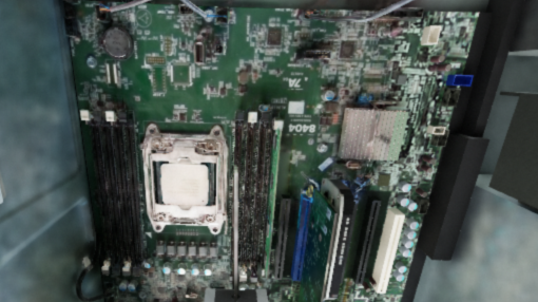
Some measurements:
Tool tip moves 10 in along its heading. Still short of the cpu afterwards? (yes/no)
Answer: No
